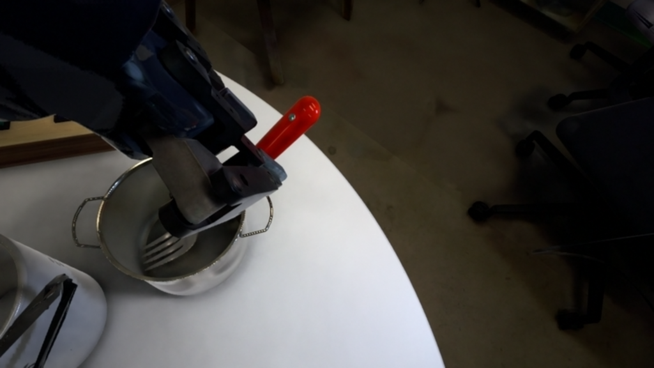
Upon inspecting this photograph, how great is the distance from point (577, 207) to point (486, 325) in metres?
0.481

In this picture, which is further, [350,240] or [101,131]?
[350,240]

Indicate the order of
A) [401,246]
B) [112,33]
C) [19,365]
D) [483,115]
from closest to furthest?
[112,33] < [19,365] < [401,246] < [483,115]

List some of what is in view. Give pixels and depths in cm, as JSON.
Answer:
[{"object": "red-handled utensil", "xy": [276, 137], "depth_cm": 21.2}, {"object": "office chair", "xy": [610, 151], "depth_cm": 82.5}, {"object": "furniture leg", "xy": [262, 5], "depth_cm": 107.3}]

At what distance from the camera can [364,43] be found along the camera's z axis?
4.998ft

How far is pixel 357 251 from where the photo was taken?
0.304 m

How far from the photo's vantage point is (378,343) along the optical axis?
0.270 meters

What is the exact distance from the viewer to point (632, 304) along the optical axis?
43.70 inches

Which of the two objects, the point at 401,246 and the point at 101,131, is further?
the point at 401,246

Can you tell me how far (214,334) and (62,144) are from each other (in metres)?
0.208

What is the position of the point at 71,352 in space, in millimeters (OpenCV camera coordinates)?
(-165, 109, 218)

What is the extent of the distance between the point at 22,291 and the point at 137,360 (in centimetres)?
10.6

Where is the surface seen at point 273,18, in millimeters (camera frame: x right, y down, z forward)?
(-240, -747, 1520)

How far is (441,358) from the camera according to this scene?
0.272 metres

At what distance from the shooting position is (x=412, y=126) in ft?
4.384

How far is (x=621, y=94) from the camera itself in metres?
0.974

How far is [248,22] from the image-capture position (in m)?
1.487

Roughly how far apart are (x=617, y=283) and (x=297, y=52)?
1.460 metres
